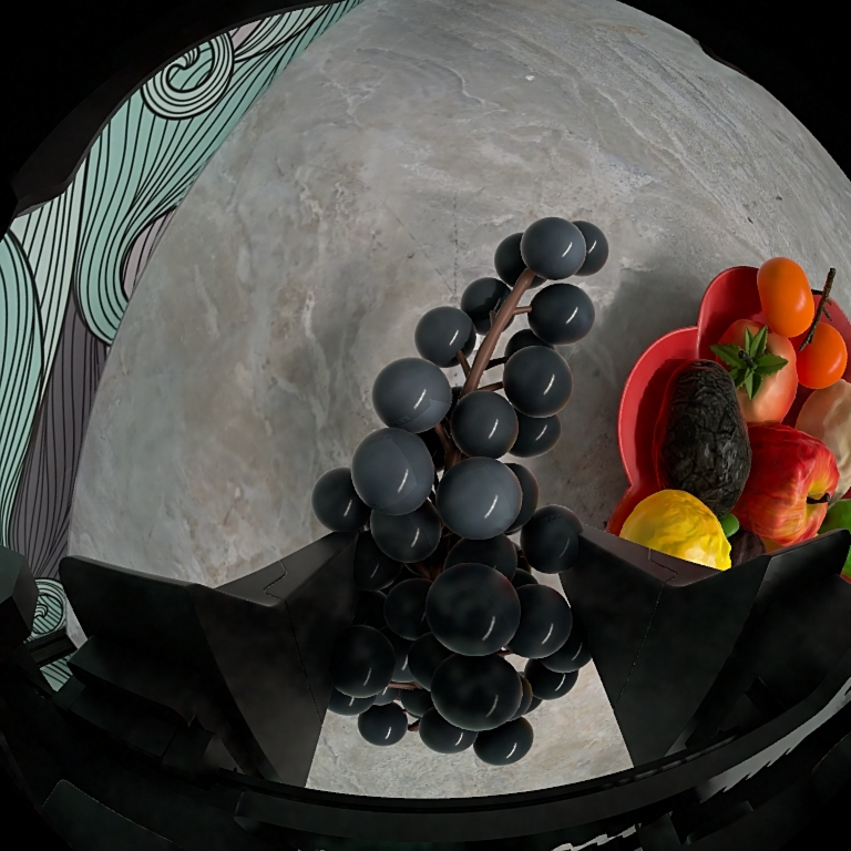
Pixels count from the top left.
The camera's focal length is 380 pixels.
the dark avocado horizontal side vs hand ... right
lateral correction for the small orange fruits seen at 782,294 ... right
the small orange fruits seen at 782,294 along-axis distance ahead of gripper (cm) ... 3.2
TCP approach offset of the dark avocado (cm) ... 4.1
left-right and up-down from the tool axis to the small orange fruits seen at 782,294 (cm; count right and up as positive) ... 16.5, 9.3
